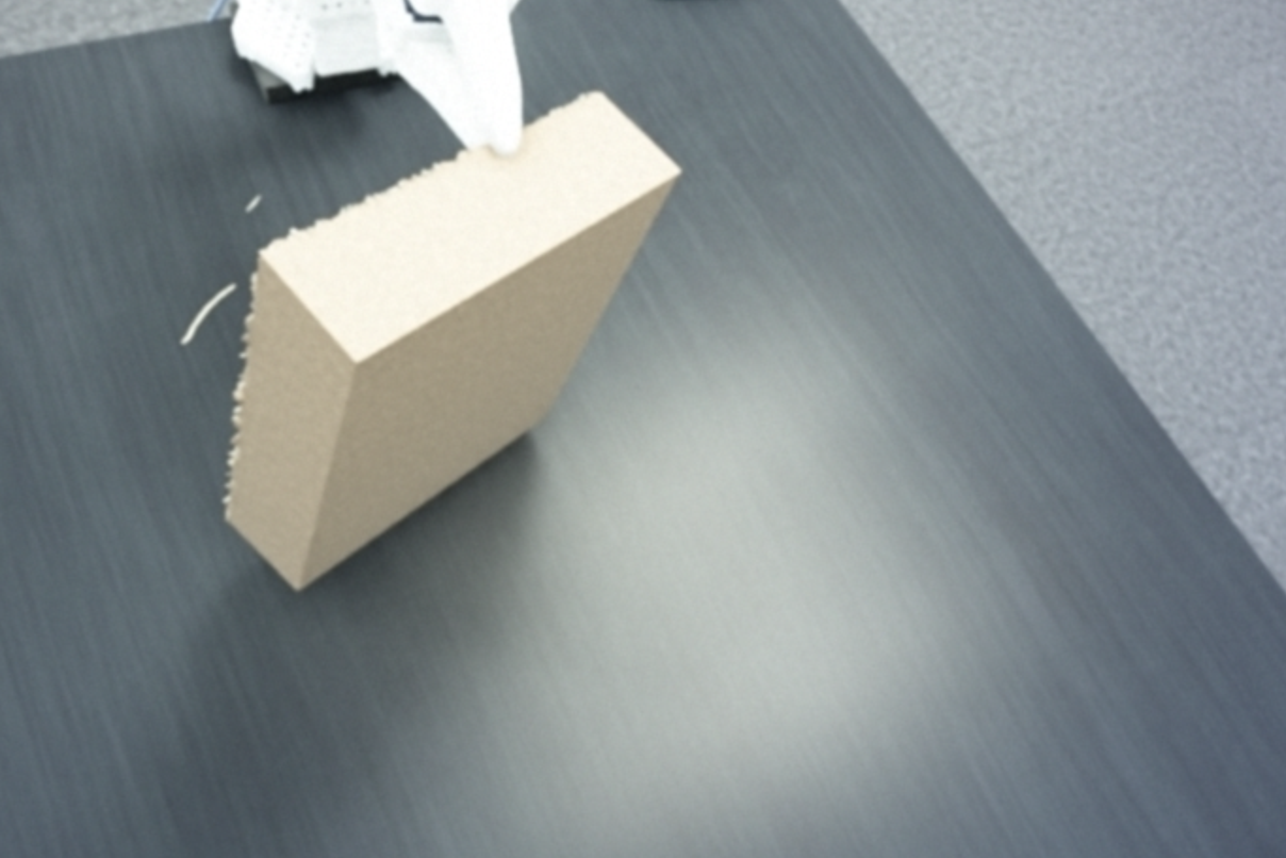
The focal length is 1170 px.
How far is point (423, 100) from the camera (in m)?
0.79
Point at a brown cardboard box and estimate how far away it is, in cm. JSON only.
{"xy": [410, 332], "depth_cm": 40.8}
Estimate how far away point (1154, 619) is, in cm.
71.8
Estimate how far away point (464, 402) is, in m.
0.53
